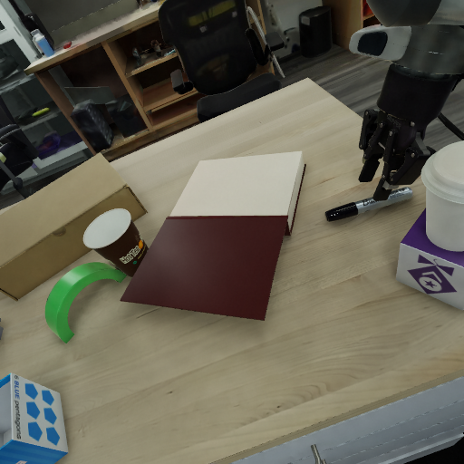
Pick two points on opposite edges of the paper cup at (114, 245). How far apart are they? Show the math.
Physical size ≈ 8.0 cm
Edges: (105, 259), (132, 221)
Size in the image = √((132 - 105)² + (259 - 221)²) = 47 px
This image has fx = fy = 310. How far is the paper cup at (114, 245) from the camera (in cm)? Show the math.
Distance from the camera = focal length × physical size / size in the image = 310 × 8.0 / 47 = 52.8 cm
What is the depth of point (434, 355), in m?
0.354
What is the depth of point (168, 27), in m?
1.653
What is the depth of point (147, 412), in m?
0.408
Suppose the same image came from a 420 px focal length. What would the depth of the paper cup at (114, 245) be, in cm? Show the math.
Distance from the camera = focal length × physical size / size in the image = 420 × 8.0 / 47 = 71.5 cm
